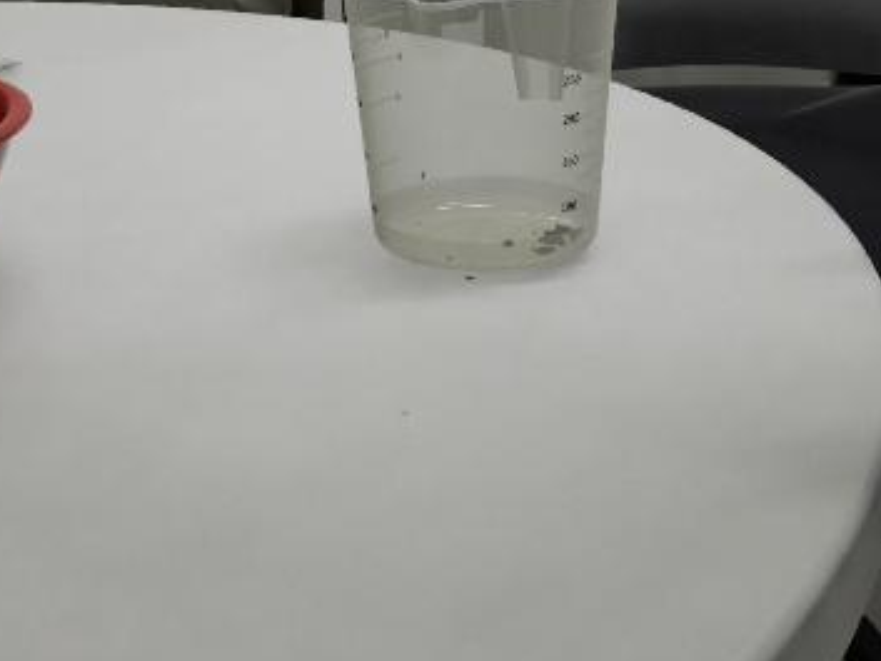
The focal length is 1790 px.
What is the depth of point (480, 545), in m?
0.363
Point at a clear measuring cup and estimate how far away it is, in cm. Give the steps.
Location: (442, 61)
Endpoints: (359, 123), (608, 89)
Size in pixels = sqrt((608 - 359)**2 + (123 - 89)**2) = 251 px
Actual size ~ 7.3 cm
Distance = focal length * actual size / size in pixels = 1790 * 7.3 / 251 = 52.1 cm
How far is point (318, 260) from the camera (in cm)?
54.2
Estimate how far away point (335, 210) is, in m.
0.592
